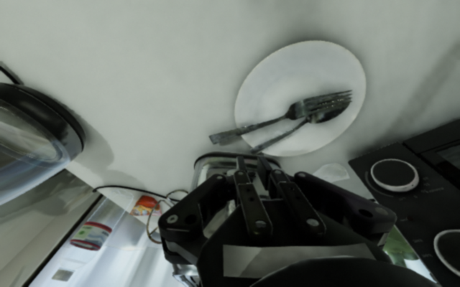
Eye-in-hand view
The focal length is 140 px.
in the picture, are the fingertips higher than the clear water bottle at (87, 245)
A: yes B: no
A: yes
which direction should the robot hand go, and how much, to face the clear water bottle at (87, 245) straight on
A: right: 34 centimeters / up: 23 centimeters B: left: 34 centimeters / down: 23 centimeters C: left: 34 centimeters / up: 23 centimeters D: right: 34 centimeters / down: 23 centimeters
B: left: 34 centimeters / down: 23 centimeters
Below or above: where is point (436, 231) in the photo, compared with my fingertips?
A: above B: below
B: below
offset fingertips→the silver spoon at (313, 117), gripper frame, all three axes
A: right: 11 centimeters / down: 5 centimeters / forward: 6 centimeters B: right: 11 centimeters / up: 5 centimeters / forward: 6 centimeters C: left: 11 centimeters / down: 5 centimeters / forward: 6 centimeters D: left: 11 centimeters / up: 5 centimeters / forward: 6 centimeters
B: right: 11 centimeters / up: 5 centimeters / forward: 6 centimeters
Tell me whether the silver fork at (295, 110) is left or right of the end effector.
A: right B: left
A: right
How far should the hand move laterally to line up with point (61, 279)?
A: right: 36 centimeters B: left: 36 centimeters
B: left: 36 centimeters
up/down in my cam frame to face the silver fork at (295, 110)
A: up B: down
A: up
